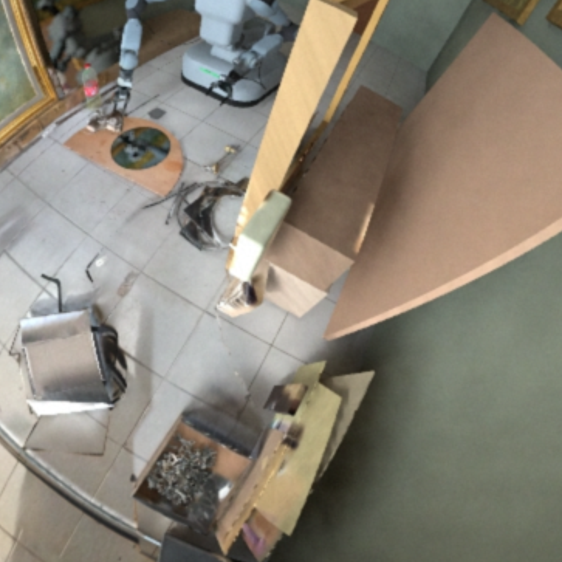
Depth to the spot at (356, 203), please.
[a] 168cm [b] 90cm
b

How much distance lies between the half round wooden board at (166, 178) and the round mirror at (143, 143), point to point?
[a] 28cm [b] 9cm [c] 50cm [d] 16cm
a

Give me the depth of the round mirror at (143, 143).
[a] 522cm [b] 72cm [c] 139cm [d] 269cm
c

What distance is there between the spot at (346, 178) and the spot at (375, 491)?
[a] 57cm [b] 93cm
b

